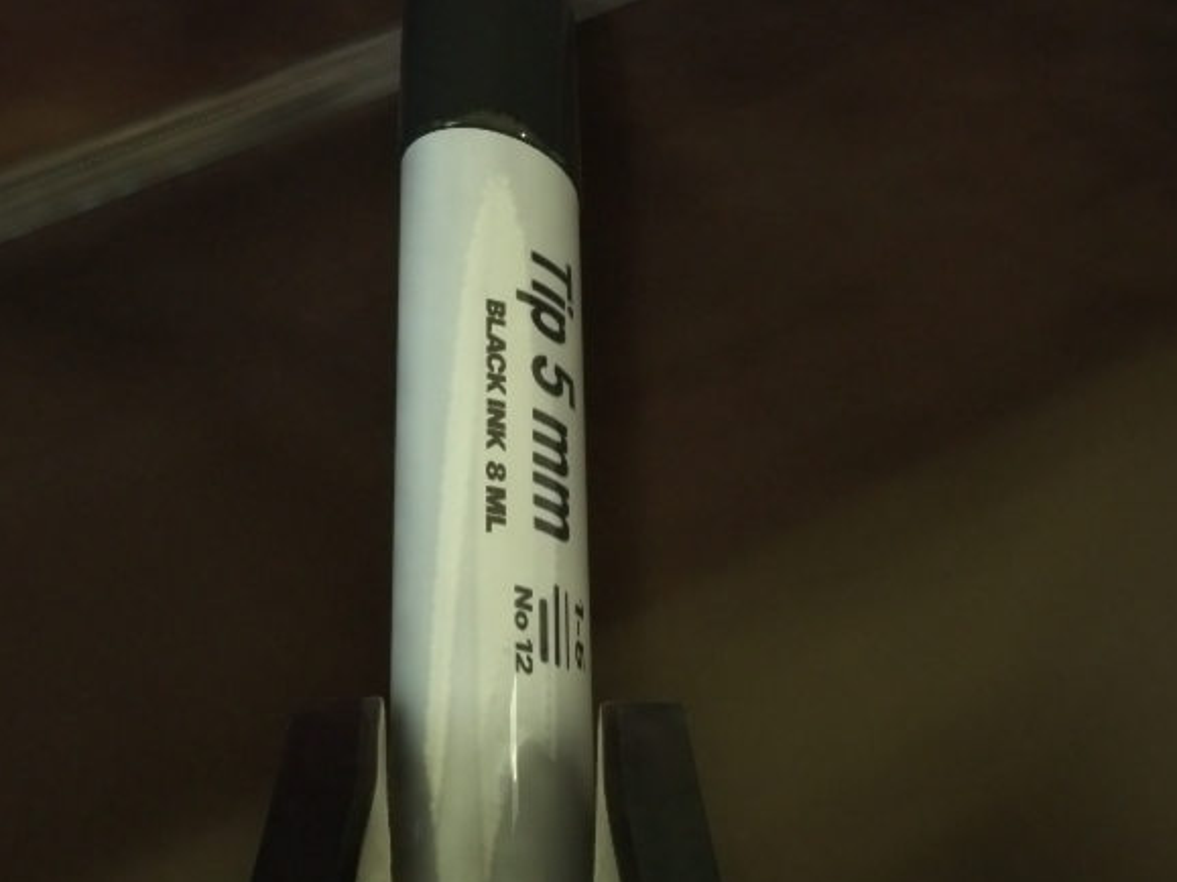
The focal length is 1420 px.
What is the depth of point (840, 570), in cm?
16.8
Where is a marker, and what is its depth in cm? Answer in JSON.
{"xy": [476, 659], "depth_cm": 11.7}
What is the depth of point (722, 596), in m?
0.17
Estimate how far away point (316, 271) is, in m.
0.20
